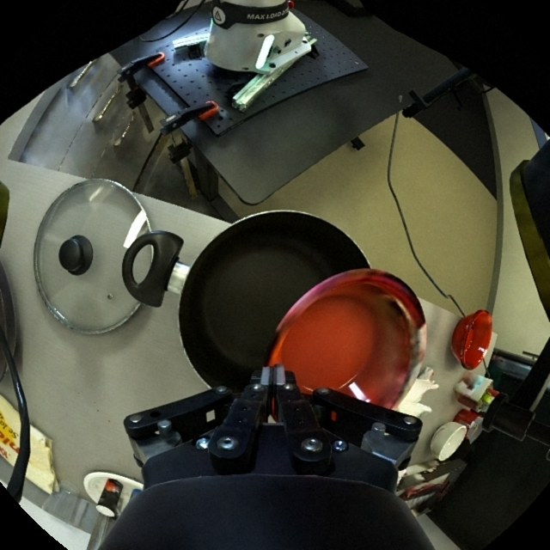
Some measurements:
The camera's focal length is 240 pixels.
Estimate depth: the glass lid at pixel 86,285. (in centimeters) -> approx. 27.2 cm
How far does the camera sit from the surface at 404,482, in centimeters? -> approx. 39.5 cm
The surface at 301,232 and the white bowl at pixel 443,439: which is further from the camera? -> the white bowl at pixel 443,439
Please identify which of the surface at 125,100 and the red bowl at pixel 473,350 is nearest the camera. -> the red bowl at pixel 473,350
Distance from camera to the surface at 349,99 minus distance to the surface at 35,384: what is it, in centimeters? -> approx. 14.9 cm
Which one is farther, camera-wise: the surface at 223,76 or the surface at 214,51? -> the surface at 223,76
